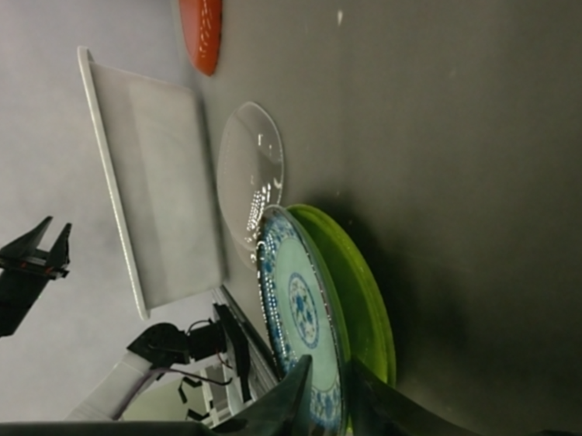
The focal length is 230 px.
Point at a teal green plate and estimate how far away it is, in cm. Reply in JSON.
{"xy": [284, 241], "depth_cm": 17.4}
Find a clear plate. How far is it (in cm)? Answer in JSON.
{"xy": [254, 172], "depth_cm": 20.1}
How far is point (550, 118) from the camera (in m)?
0.064
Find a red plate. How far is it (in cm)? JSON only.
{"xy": [198, 26], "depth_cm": 27.2}
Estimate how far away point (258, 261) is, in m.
0.214
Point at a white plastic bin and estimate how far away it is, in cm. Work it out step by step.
Pixel: (168, 226)
Edges: (137, 74), (190, 296)
Size in pixels = √((190 − 137)² + (296 − 74)²) = 228 px
Real size ≈ 36.8 cm
Depth = focal length × real size / size in pixels = 230 × 36.8 / 228 = 37.1 cm
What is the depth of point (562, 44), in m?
0.060
